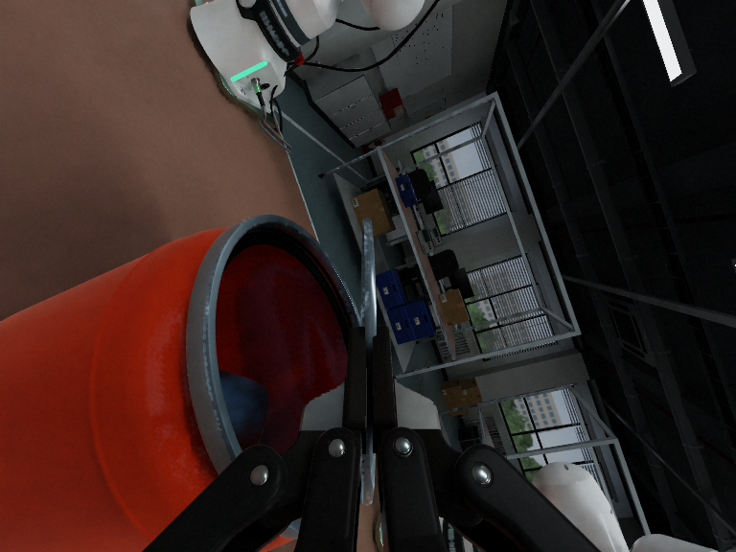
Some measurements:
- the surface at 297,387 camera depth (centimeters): 27
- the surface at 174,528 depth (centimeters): 7
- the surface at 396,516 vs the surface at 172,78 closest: surface at 396,516
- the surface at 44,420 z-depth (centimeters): 12
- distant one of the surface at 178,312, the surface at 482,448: surface at 178,312
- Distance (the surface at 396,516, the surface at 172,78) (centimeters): 61
